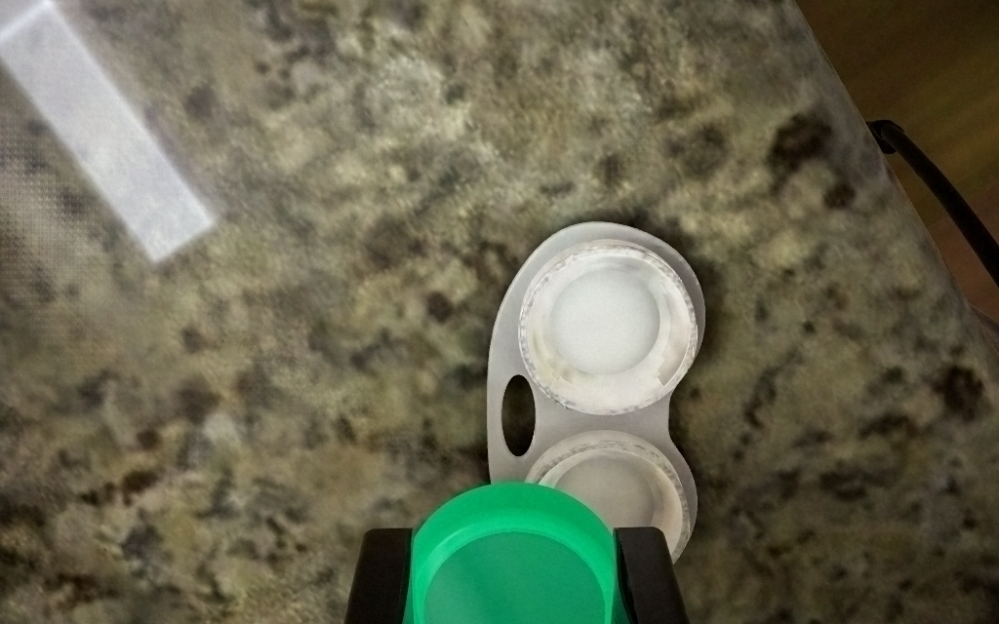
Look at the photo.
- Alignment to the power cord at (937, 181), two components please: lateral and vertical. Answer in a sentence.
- Jog 149mm to the right and 16mm up.
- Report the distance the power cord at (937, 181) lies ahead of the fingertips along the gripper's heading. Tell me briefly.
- Around 254mm forward.
